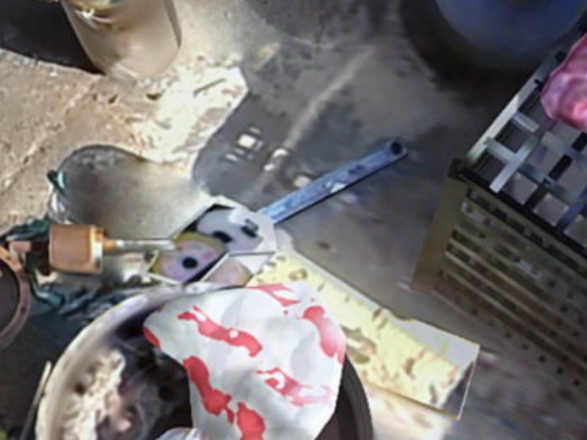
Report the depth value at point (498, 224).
417 cm
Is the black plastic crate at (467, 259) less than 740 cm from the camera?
yes
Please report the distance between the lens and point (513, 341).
436 cm
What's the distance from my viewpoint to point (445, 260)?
432 cm
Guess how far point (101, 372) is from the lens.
421 cm
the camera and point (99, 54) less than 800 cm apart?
yes
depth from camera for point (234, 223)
442 cm
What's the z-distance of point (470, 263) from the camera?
428 cm
